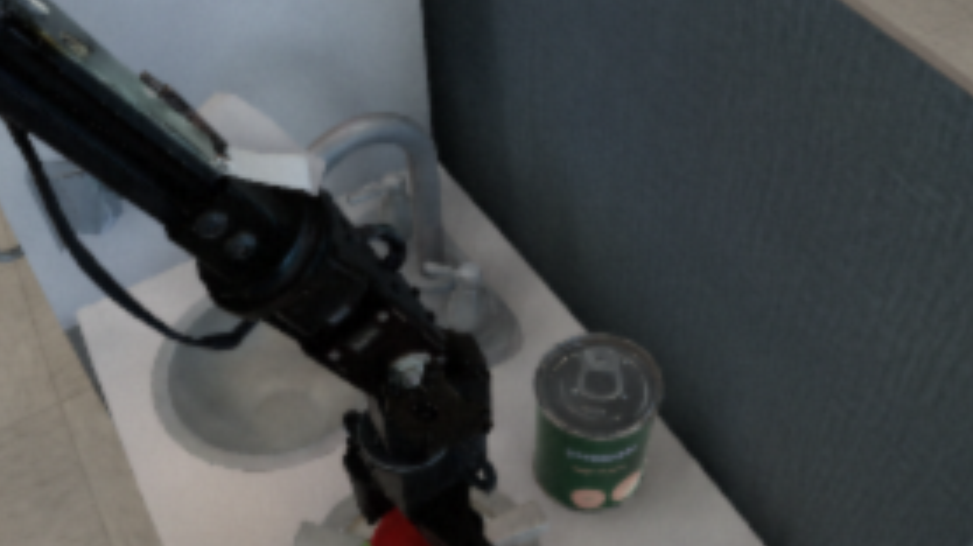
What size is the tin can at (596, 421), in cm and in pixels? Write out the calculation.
True size ≈ 10.3 cm
Edges: (596, 333), (596, 514)
Size in pixels = 514 - 333 = 181 px
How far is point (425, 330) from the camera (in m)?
0.356
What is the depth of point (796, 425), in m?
0.474
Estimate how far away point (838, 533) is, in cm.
47.0
